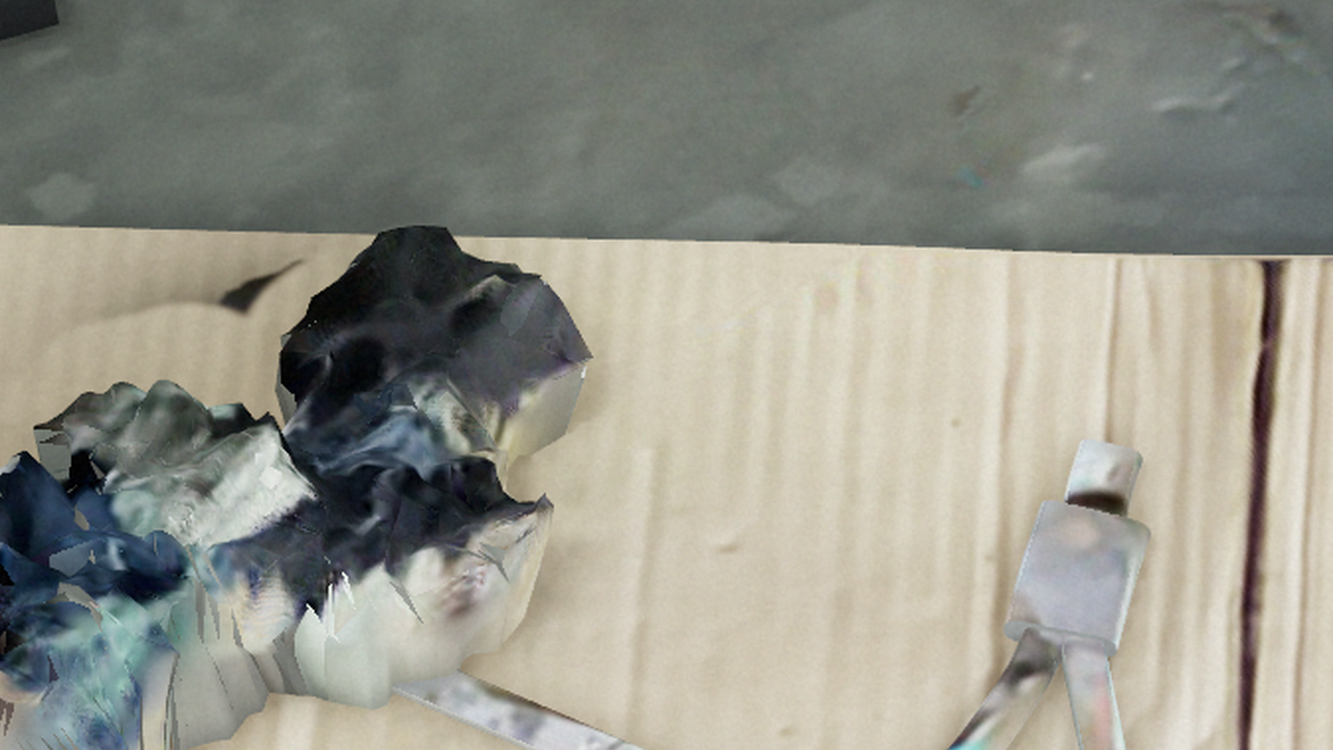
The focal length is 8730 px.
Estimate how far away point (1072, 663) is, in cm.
211.3
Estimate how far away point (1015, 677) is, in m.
2.111
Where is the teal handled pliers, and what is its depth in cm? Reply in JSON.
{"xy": [1096, 555], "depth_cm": 213.2}
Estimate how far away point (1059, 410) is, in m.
2.172
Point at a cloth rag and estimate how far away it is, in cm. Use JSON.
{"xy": [410, 351], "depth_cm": 214.5}
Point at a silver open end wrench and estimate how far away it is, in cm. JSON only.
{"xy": [602, 749], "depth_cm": 210.6}
